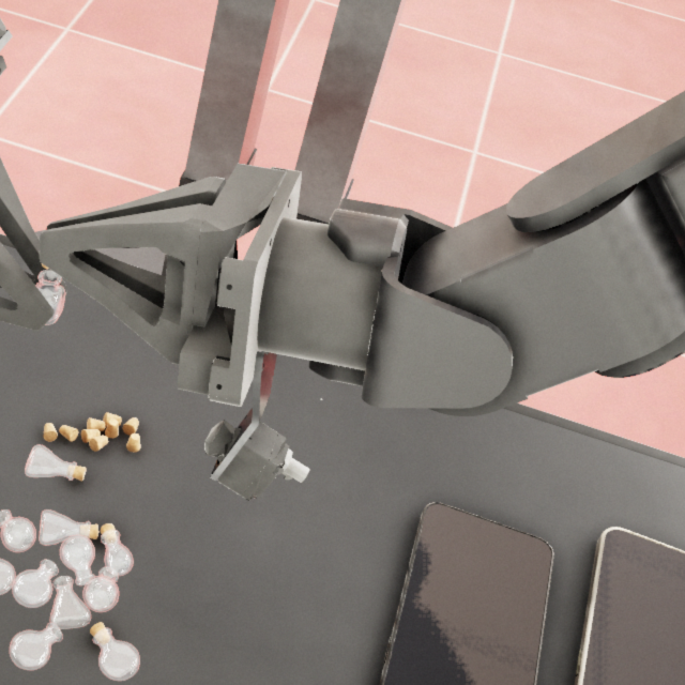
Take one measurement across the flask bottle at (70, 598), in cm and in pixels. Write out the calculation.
Real size ≈ 2.6 cm
Edge pixels: (70, 577), (70, 628)
Size in the image = 628 - 577 = 51 px
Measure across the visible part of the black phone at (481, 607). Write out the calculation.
Real size ≈ 7.6 cm
Edge pixels: (402, 592), (544, 620)
Size in the image = √((544 - 402)² + (620 - 592)²) = 145 px
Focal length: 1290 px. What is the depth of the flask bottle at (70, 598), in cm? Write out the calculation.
Distance from the camera = focal length × real size / size in the image = 1290 × 2.6 / 51 = 65.8 cm
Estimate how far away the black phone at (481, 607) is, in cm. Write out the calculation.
Distance from the camera = focal length × real size / size in the image = 1290 × 7.6 / 145 = 67.6 cm
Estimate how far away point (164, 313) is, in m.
0.539
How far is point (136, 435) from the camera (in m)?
0.723
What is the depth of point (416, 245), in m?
0.547
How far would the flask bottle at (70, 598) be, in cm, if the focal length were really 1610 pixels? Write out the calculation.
Distance from the camera = focal length × real size / size in the image = 1610 × 2.6 / 51 = 82.1 cm
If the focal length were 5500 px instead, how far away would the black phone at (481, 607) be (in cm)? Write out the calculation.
Distance from the camera = focal length × real size / size in the image = 5500 × 7.6 / 145 = 288.3 cm
